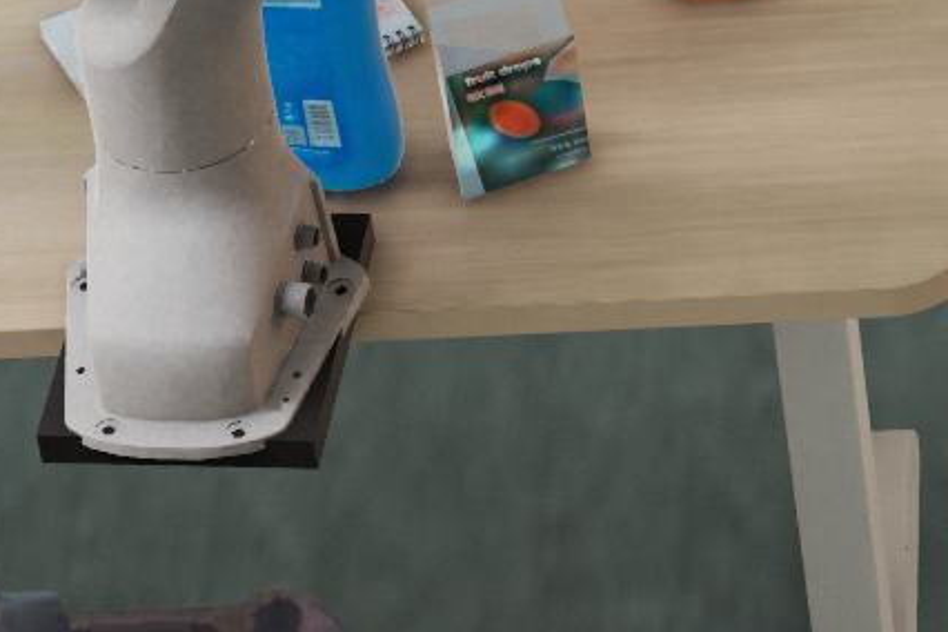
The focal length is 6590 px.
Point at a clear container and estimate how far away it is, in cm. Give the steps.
Pixel: (484, 123)
Opposite edges: (443, 116), (581, 93)
Apparent size = sqrt((581 - 443)**2 + (116 - 93)**2) = 140 px
Real size ~ 8.6 cm
Depth = focal length * real size / apparent size = 6590 * 8.6 / 140 = 404.8 cm
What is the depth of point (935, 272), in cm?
396.2
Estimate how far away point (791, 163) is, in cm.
405.7
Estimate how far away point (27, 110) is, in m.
4.215
